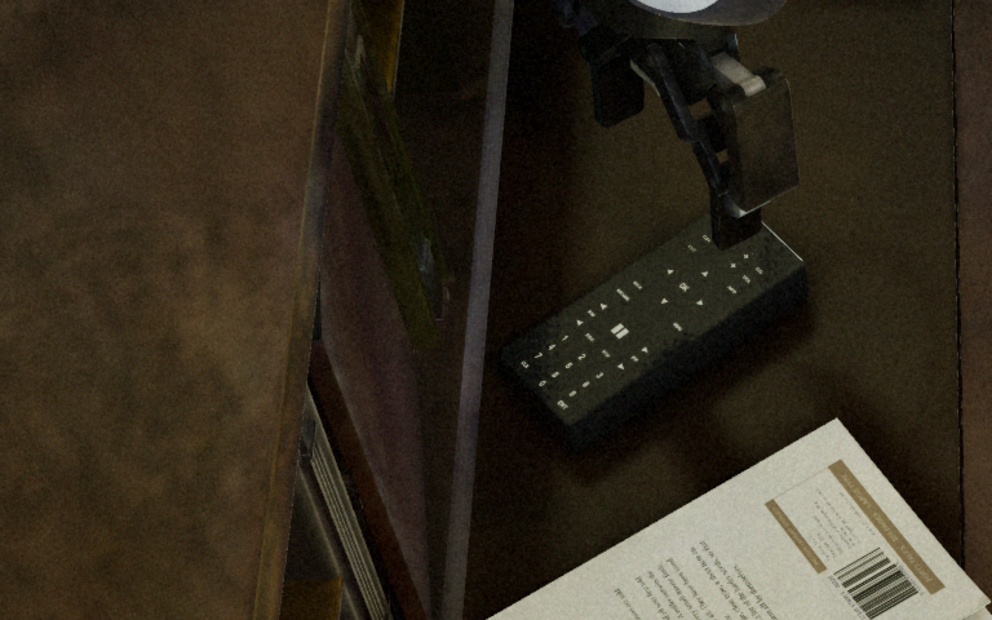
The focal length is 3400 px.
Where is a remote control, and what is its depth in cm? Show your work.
Location: (579, 398)
Endpoints: (532, 407), (780, 238)
Span in pixels = √((780 - 532)² + (407 - 238)²) = 300 px
Actual span ≈ 14.0 cm
Distance from the camera = focal length · actual span / span in pixels = 3400 · 14.0 / 300 = 158.7 cm
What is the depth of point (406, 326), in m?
1.56
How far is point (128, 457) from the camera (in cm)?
127.1
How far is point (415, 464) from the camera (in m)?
1.53
